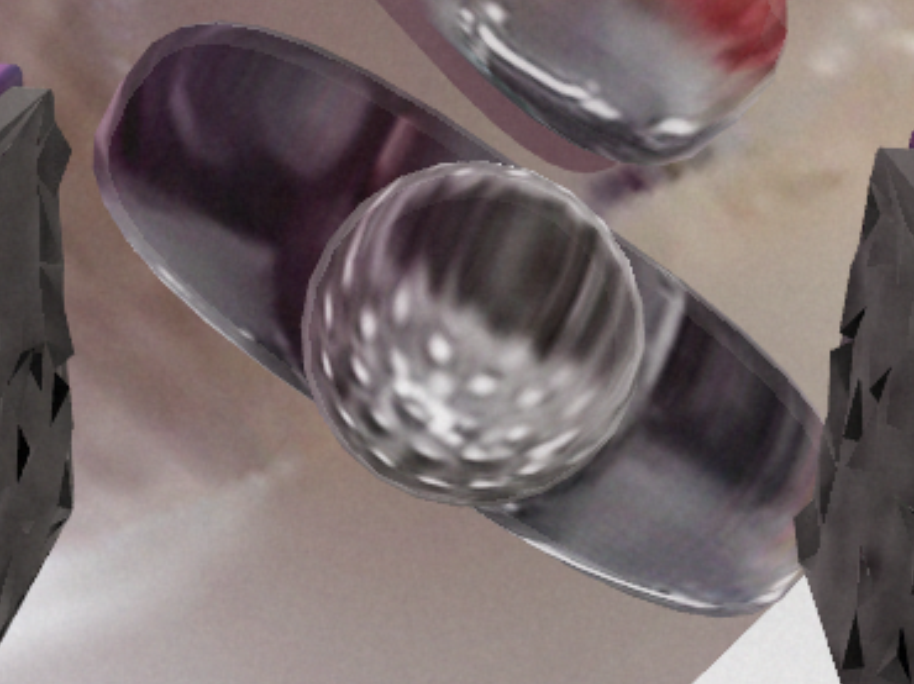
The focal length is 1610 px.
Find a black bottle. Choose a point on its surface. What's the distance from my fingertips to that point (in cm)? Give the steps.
Where the fingertips would meet: at (450, 336), depth ≈ 9.1 cm
Black bottle: at (645, 485), depth ≈ 13.1 cm
Ahead = object depth − fingertip depth = 13.1 − 9.1 = 4.0 cm
Right of the fingertips ≈ 1.6 cm
Down from the fingertips ≈ 0.8 cm
Distance = √(ahead² + right² + down²) = √(4.0² + 1.6² + 0.8²) = 4.4 cm
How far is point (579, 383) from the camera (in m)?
0.110
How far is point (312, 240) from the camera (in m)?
0.128
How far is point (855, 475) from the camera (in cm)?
8.4
